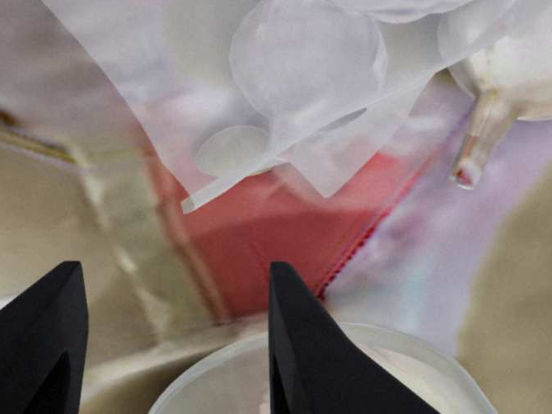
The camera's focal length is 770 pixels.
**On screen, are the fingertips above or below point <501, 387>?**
Above

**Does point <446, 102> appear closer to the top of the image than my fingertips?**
Yes

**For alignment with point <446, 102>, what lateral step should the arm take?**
Right: 2.6 inches

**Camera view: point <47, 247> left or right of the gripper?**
Left

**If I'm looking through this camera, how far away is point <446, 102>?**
8.1 inches

